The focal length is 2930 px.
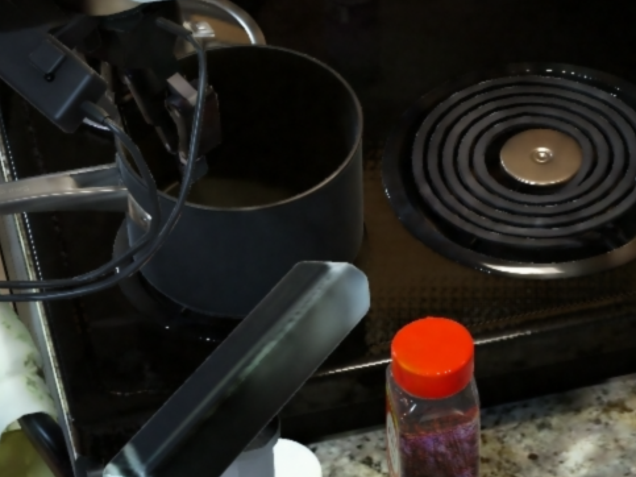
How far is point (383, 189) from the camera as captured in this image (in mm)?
2190

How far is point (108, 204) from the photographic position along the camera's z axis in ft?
6.741

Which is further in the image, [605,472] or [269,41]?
[269,41]

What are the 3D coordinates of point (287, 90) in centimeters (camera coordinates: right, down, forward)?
(-2.2, -10.8, 214.1)

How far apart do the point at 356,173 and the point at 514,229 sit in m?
0.146

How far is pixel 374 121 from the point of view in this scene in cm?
224.4

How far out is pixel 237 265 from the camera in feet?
6.692

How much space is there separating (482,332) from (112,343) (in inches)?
10.36

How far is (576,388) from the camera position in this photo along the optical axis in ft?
6.937

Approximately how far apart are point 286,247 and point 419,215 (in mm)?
170

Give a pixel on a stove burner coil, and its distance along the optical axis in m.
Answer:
(528, 158), 2.193 m

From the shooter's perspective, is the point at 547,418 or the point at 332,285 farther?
the point at 547,418

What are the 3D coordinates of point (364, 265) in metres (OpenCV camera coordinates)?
(0.033, 0.020, 2.130)

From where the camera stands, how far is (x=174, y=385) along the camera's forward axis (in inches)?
80.59

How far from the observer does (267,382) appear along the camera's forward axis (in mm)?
1450

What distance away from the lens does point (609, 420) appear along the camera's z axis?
2091mm

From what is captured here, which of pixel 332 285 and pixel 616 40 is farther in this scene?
pixel 616 40

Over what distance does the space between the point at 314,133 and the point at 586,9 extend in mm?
296
